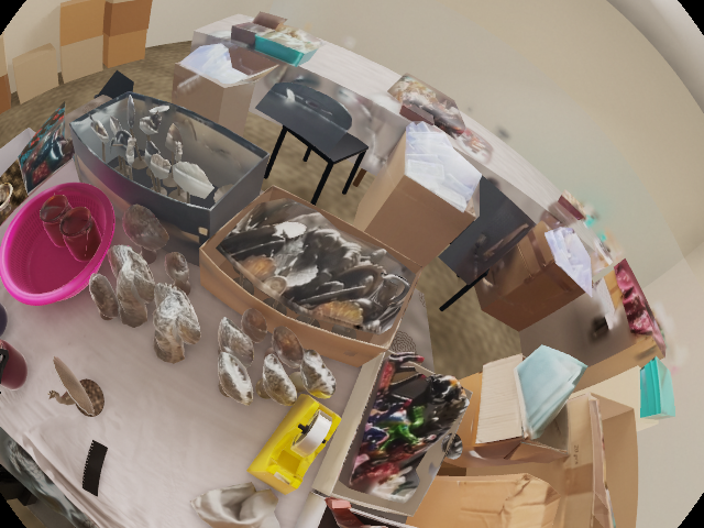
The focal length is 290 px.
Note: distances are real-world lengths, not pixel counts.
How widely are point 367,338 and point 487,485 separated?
1.359 feet

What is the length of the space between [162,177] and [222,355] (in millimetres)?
391

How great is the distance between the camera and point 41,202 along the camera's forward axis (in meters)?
0.372

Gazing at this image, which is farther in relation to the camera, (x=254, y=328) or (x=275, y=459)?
(x=254, y=328)

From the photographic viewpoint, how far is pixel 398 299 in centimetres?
52.7

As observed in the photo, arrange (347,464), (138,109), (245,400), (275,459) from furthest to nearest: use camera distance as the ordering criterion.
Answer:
(138,109), (347,464), (245,400), (275,459)

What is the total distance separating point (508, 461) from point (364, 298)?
55.1 centimetres

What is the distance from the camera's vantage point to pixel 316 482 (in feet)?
1.367

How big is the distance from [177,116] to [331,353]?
26.68 inches

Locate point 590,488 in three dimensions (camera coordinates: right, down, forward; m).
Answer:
(0.492, 0.465, 0.317)

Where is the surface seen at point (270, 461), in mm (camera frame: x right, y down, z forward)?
(-127, 305, 362)

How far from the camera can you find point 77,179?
19.31 inches

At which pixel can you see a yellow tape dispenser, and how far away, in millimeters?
[290, 473], 359 millimeters

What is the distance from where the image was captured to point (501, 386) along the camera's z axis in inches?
19.46

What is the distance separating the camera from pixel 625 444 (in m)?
0.488

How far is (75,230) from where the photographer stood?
0.426m

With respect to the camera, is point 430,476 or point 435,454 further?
point 435,454

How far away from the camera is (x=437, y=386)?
21.02 inches

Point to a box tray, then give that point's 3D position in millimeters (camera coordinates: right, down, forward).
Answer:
(428,463), at (154, 402, 472)
